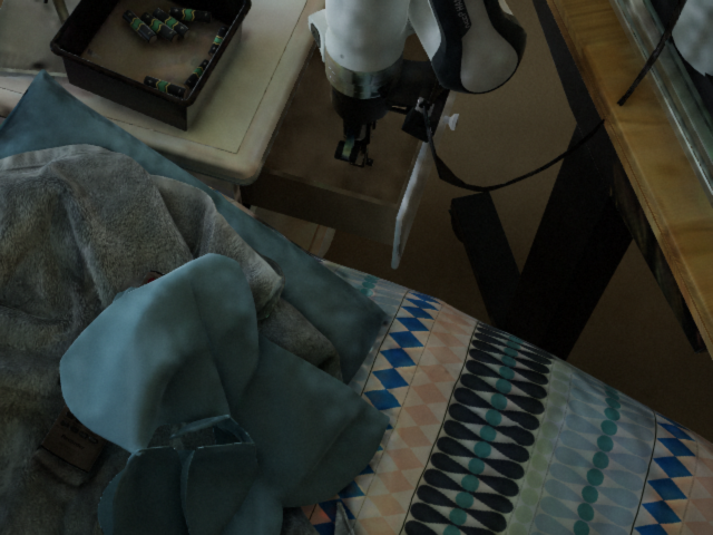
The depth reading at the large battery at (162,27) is 1105 mm.
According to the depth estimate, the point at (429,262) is 1809 mm from the camera.
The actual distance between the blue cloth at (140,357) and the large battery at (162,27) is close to 477 mm.
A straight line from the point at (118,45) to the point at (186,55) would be 78 mm long.
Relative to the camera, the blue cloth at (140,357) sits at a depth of 786 mm.
